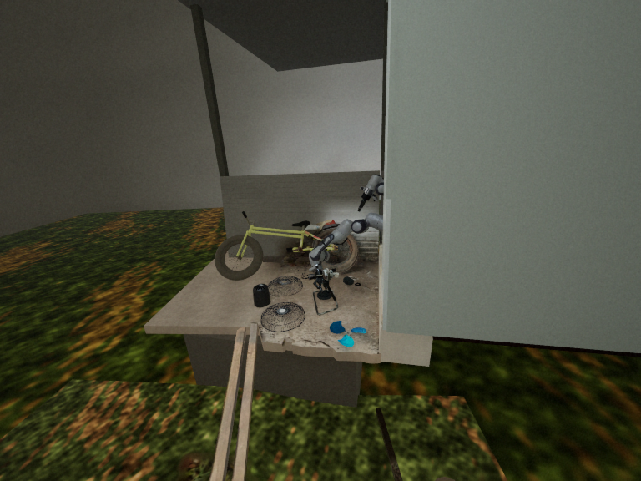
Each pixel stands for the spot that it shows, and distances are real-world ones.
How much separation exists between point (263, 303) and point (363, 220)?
3.226 ft

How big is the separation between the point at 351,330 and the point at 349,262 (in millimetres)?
885

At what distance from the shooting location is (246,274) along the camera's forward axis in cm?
248.7

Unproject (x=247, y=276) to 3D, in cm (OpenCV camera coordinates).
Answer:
(-67.9, 33.8, 249.6)

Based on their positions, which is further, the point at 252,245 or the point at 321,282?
the point at 252,245

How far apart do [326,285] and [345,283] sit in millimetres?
355

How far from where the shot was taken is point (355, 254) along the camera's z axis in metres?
2.564

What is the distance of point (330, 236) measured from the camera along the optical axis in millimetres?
2059

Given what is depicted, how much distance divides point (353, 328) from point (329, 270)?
17.85 inches

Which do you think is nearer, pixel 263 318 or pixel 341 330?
pixel 341 330

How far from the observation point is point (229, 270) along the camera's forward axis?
252.2 cm

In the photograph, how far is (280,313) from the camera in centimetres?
187.1

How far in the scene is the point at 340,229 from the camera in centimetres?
205.8

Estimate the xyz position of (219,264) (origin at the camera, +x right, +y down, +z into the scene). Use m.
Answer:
(-0.953, 0.224, 2.522)

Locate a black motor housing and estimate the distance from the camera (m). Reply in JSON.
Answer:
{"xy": [264, 300], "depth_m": 2.058}

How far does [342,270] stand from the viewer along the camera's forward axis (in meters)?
2.513

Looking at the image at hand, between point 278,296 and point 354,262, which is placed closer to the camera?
point 278,296

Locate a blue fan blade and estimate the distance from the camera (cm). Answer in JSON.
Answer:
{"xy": [338, 328], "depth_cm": 174.0}

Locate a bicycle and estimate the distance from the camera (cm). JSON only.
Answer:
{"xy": [226, 246], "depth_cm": 261.2}

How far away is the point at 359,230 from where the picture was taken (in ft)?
6.408

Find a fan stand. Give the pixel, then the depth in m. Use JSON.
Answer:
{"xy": [326, 272], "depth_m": 1.966}
